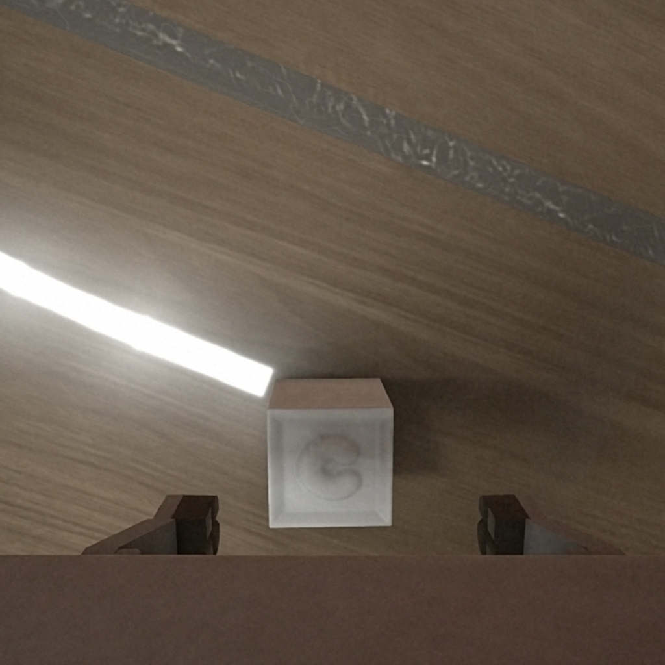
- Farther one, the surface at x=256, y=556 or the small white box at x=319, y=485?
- The small white box at x=319, y=485.
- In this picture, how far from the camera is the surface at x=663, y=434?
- Approximately 29.7 cm.
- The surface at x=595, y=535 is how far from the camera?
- Approximately 30.5 cm.
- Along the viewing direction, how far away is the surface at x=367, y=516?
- Approximately 24.3 cm.
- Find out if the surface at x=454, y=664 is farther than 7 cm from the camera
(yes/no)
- Yes.
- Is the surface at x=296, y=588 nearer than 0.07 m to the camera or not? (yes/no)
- No.
